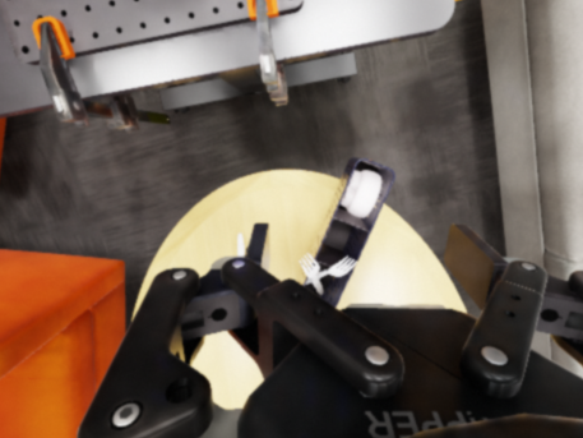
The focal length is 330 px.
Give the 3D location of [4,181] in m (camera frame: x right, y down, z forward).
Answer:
(-0.989, -0.131, 1.175)

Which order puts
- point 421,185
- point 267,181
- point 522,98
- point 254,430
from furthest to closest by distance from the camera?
1. point 421,185
2. point 522,98
3. point 267,181
4. point 254,430

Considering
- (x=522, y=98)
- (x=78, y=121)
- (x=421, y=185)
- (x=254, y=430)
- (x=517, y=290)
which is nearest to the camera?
(x=254, y=430)

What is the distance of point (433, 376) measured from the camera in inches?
2.95

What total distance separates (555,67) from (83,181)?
1.372m

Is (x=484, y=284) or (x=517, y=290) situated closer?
(x=517, y=290)

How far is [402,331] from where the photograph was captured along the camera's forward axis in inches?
3.46

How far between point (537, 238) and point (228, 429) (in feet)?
3.252

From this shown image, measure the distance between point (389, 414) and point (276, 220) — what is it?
0.534m

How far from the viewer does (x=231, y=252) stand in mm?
615

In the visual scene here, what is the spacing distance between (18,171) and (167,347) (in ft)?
4.676

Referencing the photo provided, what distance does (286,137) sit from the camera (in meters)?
1.095

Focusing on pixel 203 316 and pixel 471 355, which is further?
pixel 203 316

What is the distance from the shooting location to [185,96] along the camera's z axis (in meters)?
1.013

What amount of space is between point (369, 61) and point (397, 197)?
454mm

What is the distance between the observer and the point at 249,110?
108.0 centimetres

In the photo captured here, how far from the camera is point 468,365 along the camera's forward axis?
7.1cm

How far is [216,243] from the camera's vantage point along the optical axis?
2.009 feet

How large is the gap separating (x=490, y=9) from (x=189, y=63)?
851 mm

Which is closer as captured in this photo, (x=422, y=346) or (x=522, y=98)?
(x=422, y=346)

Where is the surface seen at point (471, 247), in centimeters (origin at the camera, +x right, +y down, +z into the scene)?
(7.6, 1.2, 13.6)

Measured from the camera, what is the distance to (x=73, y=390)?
0.853 meters

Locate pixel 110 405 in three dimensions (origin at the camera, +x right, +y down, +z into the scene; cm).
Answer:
(-3.5, 3.6, 6.7)
